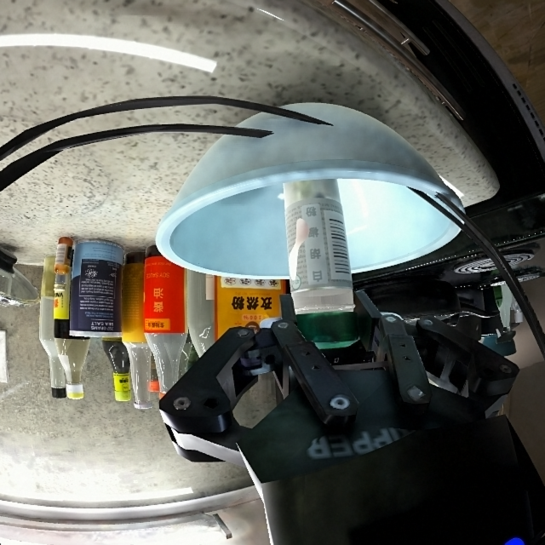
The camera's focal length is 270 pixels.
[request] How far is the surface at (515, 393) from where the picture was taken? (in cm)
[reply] I'd say 111.6 cm.
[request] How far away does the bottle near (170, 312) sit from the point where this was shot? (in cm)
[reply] It's 37.0 cm away.
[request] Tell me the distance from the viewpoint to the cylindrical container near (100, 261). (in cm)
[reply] Around 33.8 cm.
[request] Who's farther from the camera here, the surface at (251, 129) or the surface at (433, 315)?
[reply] The surface at (433, 315) is the farther one.
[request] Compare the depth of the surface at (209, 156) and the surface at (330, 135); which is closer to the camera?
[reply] the surface at (330, 135)
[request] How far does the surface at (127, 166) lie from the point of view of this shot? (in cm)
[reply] Roughly 18.7 cm from the viewpoint.
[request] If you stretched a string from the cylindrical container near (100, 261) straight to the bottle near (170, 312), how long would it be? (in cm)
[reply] ~12.6 cm
